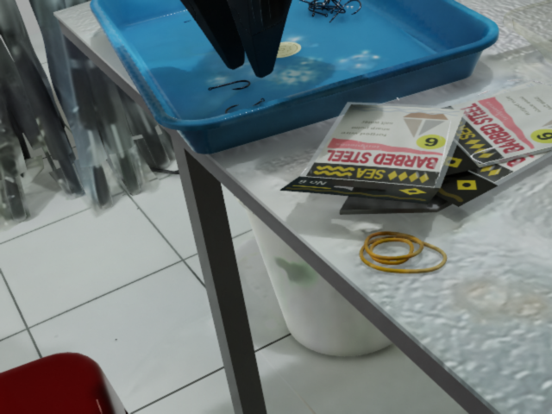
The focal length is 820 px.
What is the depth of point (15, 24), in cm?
168.5
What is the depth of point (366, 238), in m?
0.375
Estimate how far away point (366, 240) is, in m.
0.374
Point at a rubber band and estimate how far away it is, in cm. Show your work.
Position in the image: (408, 237)
Edges: (361, 248), (446, 258)
Span in pixels = sqrt((446 - 361)**2 + (258 - 248)**2) = 86 px
Real span ~ 3.9 cm
Distance from the camera = focal length * real span / span in pixels = 820 * 3.9 / 86 = 37.2 cm
